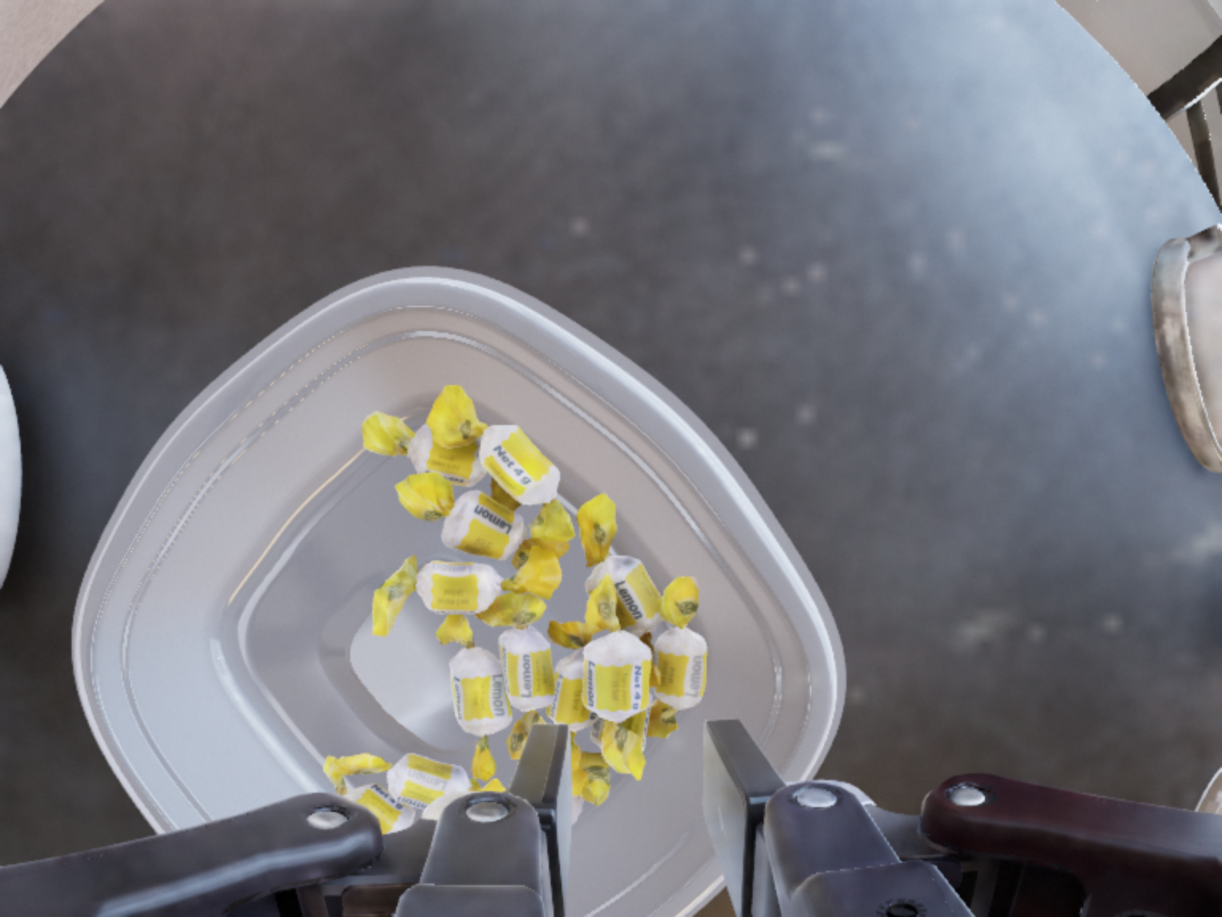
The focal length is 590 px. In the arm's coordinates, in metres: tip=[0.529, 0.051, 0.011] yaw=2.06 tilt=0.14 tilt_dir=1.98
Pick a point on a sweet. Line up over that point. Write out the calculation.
Sweet: pixel (619, 678)
Going straight down, the gripper lands at: (603, 697)
Gap right in the image ~ 0.004 m
Gap up in the image ~ 0.006 m
Image right, in the arm's axes = (cos(yaw), sin(yaw)) = (cos(2.06), sin(2.06)) = (-0.470, 0.883)
Image up, in the arm's axes = (-sin(yaw), cos(yaw)) = (-0.883, -0.470)
Move = gap right * image right + gap up * image up = 0.004 * (-0.470, 0.883) + 0.006 * (-0.883, -0.470) = (-0.007, 0.001) m
Goal = tip + move = (0.529, 0.051) + (-0.007, 0.001) = (0.522, 0.052) m
Distance to move = sqrt((-0.007)**2 + 0.001**2) = 0.007 m
Lined up before moving (within 0.02 m)? 0.007 < 0.02, so yes
